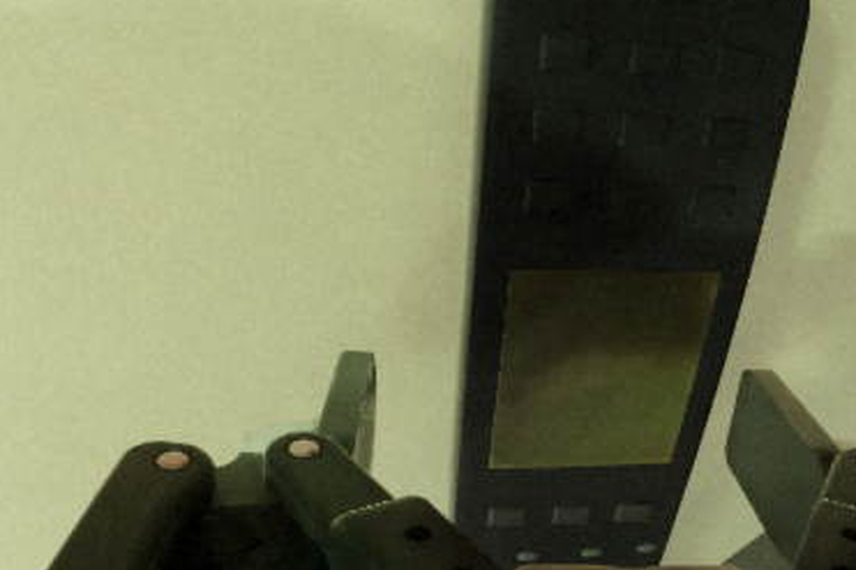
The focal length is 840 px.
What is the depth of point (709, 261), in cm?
14.4
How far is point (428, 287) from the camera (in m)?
0.164
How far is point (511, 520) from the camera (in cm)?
17.4
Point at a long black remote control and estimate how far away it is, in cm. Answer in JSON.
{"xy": [594, 123], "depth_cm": 12.9}
